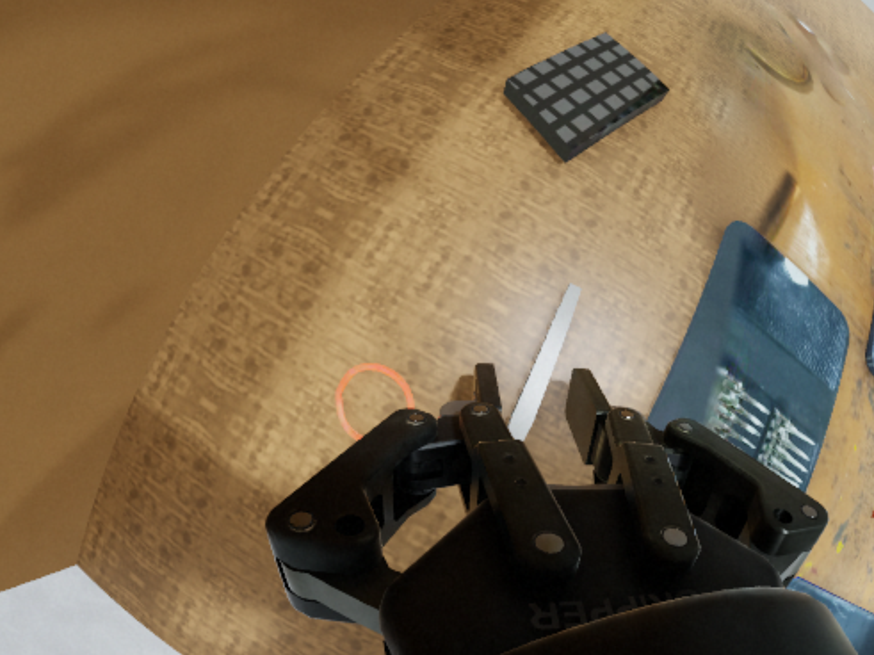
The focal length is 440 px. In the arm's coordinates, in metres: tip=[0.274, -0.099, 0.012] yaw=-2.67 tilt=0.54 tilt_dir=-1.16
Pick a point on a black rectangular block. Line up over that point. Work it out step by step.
Black rectangular block: at (586, 93)
Where the gripper would land: (528, 388)
Gap right in the picture: about 0.029 m
Gap up in the picture: about 0.154 m
Picture right, in the arm's axes = (cos(yaw), sin(yaw)) = (cos(-2.67), sin(-2.67)) = (-0.891, -0.454)
Picture up, in the arm's axes = (-sin(yaw), cos(yaw)) = (0.454, -0.891)
Move = gap right * picture right + gap up * picture up = 0.029 * (-0.891, -0.454) + 0.154 * (0.454, -0.891) = (0.044, -0.150) m
Goal = tip + move = (0.274, -0.099) + (0.044, -0.150) = (0.318, -0.249) m
Distance to move = sqrt(0.044^2 + (-0.150)^2) = 0.156 m
Lined up to begin with (within 0.02 m)? 0.156 >= 0.02, so no
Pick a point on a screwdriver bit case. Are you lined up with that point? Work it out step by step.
Screwdriver bit case: at (760, 321)
Where the gripper would land: (528, 388)
Gap right in the picture: about 0.125 m
Gap up in the picture: about 0.041 m
Picture right, in the arm's axes = (cos(yaw), sin(yaw)) = (cos(-2.67), sin(-2.67)) = (-0.891, -0.454)
Picture up, in the arm's axes = (-sin(yaw), cos(yaw)) = (0.454, -0.891)
Move = gap right * picture right + gap up * picture up = 0.125 * (-0.891, -0.454) + 0.041 * (0.454, -0.891) = (-0.093, -0.093) m
Goal = tip + move = (0.274, -0.099) + (-0.093, -0.093) = (0.181, -0.192) m
Distance to move = sqrt((-0.093)^2 + (-0.093)^2) = 0.132 m
Lined up (within 0.02 m)? 0.132 >= 0.02, so no
